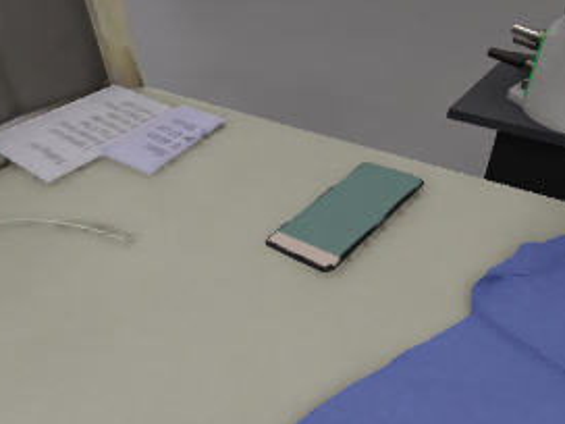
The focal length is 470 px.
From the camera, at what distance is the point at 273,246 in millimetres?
424

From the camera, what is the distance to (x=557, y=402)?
0.284m

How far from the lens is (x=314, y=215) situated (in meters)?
0.453

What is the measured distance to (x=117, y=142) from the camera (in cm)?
59.2

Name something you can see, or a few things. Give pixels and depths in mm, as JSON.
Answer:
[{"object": "white paper card", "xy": [46, 159], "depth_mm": 560}, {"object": "smartphone", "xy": [333, 225], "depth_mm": 438}, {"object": "small leaflet", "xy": [154, 144], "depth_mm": 583}]

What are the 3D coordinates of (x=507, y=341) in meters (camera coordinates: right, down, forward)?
(0.162, 0.096, 0.326)

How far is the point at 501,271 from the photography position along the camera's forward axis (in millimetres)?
374

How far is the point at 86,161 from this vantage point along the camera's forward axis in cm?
56.7

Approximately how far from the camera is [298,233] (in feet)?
1.417

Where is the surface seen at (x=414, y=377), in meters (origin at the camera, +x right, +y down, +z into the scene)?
(0.089, 0.114, 0.303)

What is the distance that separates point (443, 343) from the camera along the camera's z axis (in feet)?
1.074

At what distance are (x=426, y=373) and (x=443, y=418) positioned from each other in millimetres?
34
